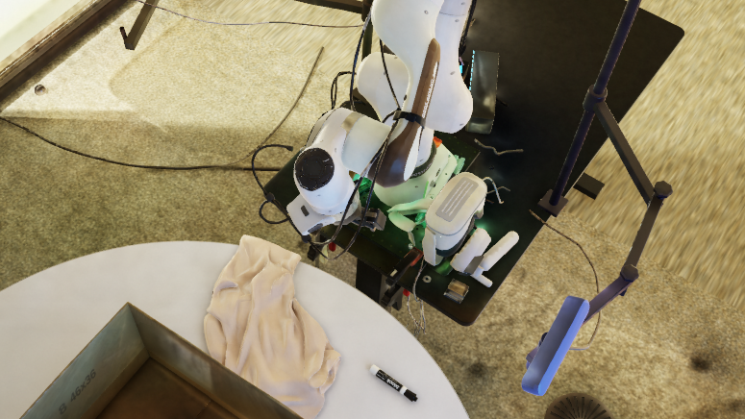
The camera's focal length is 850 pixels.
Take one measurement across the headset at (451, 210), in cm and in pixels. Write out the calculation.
True size ≈ 22.1 cm
Edges: (409, 239), (486, 186)
Size in pixels = √((486 − 409)² + (239 − 186)²) = 93 px
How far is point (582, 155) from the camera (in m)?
2.168
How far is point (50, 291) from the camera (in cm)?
194.8
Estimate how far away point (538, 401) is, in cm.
260.8
